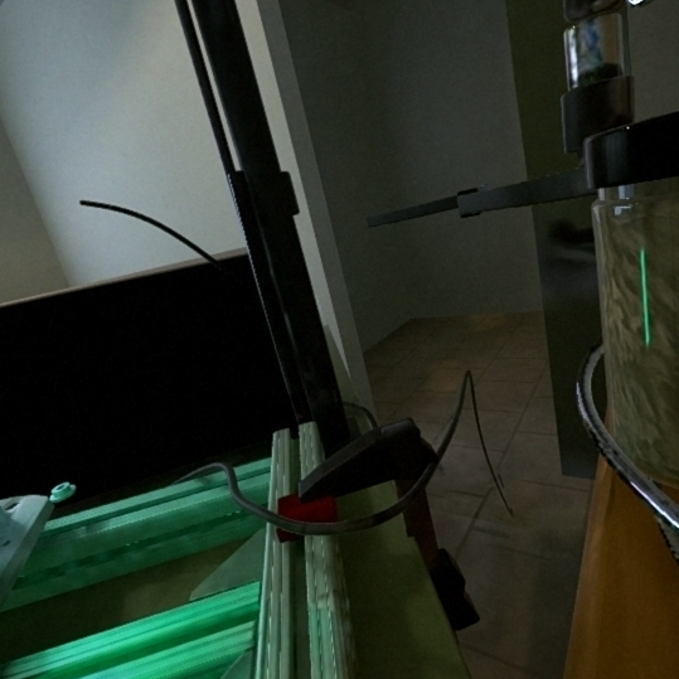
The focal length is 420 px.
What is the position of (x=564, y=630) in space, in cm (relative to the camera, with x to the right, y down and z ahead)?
(51.0, 65.6, 94.8)

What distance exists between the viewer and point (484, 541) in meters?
1.242

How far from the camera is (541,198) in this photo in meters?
0.267

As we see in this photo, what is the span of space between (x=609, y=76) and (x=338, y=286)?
1.564 meters

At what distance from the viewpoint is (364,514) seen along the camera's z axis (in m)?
0.306

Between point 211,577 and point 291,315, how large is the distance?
0.196 metres

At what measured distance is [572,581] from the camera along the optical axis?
105.1 centimetres

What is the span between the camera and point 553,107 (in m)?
1.053

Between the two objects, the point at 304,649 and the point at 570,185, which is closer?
the point at 304,649

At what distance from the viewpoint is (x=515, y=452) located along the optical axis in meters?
1.590

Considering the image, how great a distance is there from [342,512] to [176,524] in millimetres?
115

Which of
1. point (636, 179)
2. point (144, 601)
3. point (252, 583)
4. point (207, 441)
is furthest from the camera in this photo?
point (207, 441)

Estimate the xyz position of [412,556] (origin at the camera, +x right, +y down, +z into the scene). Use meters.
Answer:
(0.045, 0.132, 0.260)

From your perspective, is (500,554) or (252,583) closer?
(252,583)

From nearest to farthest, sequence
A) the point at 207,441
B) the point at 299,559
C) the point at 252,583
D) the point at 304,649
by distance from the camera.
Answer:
1. the point at 304,649
2. the point at 252,583
3. the point at 299,559
4. the point at 207,441

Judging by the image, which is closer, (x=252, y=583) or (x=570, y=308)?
(x=252, y=583)

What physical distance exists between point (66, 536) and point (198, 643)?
168 millimetres

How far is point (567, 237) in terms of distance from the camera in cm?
114.2

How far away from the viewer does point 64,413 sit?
0.407 metres

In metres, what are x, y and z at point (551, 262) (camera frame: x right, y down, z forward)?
(0.615, -0.223, 1.190)

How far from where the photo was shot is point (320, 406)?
384 mm

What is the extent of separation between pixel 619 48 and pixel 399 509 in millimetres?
252

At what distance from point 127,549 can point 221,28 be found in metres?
0.378
